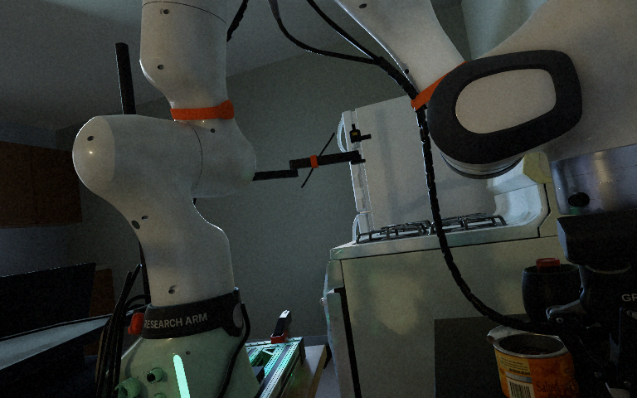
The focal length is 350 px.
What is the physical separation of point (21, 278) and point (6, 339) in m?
0.109

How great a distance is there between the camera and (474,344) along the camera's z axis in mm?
624

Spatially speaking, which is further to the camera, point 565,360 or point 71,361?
point 71,361

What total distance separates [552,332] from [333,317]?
0.720 metres

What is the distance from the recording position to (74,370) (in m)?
0.589

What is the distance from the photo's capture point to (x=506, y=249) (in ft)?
2.827

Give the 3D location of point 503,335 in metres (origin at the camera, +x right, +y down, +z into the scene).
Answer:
(0.249, 0.183, 0.476)

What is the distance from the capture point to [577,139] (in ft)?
0.902

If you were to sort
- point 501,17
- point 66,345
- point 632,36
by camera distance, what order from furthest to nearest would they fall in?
point 501,17 > point 66,345 > point 632,36

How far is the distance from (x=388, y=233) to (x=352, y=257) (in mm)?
134

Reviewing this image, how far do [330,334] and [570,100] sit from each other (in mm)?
973

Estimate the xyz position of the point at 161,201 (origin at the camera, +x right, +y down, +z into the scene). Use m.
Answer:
(-0.191, 0.003, 0.432)

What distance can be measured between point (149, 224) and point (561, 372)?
0.517 metres

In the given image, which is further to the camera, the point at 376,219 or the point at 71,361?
the point at 376,219

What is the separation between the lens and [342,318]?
993mm

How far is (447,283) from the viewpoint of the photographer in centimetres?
90.4

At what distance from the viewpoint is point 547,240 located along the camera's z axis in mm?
834

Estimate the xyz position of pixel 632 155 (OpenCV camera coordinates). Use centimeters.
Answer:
(22.4, -3.1, 25.3)

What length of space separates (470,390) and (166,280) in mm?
424

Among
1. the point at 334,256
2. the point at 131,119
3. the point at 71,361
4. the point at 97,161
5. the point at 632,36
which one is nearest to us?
the point at 632,36

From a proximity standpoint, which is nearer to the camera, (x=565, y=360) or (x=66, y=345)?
(x=565, y=360)

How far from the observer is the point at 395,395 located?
93.9 centimetres

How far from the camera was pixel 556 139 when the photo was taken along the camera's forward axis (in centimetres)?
28.1
